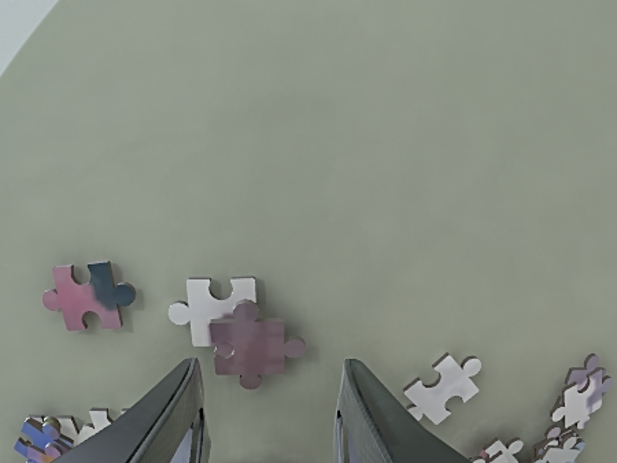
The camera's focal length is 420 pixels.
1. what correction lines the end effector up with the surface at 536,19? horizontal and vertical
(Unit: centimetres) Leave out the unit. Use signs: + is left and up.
(-7.1, 9.0)
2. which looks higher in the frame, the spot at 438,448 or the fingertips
the fingertips
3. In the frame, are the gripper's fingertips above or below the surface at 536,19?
below
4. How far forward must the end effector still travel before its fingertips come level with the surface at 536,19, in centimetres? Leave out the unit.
3.5
